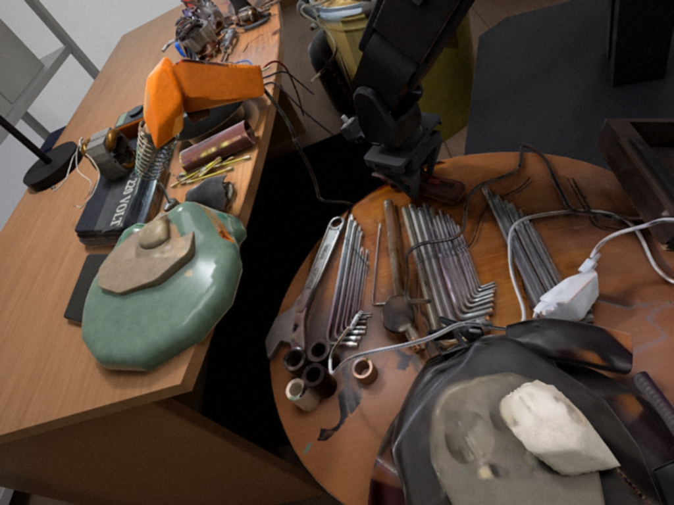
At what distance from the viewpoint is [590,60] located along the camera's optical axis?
2.910ft

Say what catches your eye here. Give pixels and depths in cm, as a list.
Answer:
- red utility knife (434, 188): 61.9 cm
- off-white angular block (570, 453): 29.7 cm
- green rounded slab (183, 277): 43.7 cm
- hex key (462, 301): 50.9 cm
- orange soldering gun (201, 83): 43.5 cm
- soldering iron stand (166, 208): 55.5 cm

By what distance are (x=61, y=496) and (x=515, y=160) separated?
86.3cm

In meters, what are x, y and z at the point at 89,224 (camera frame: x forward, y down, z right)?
(0.587, -0.038, -0.335)

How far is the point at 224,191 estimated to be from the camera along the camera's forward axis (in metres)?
0.537

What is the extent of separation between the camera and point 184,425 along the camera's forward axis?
0.515m

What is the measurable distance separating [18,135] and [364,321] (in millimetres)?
722

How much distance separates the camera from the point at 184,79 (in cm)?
43.0

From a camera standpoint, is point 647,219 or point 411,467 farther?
point 647,219

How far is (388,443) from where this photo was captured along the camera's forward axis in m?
0.417

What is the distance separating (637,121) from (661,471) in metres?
0.370

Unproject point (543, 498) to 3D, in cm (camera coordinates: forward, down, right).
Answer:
(30.7, 17.5, 14.6)

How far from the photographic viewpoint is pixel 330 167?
1422 millimetres

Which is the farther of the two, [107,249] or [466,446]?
[107,249]

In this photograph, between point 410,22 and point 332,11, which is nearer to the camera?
point 410,22

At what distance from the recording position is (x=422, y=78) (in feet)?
1.582

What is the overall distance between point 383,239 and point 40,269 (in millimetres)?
500

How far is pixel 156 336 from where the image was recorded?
407 millimetres
